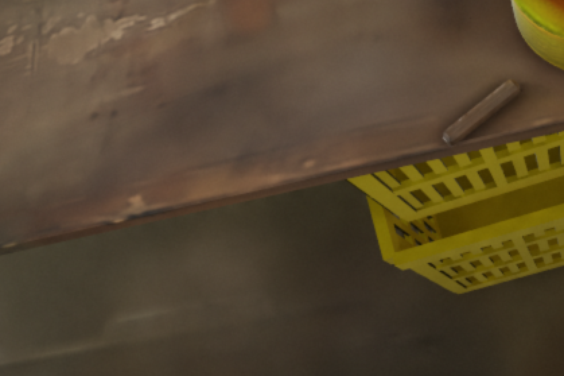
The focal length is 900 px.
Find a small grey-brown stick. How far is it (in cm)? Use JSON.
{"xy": [493, 103], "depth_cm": 63.8}
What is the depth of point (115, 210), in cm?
73.6
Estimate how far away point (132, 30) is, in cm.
80.8
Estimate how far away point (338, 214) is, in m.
1.448
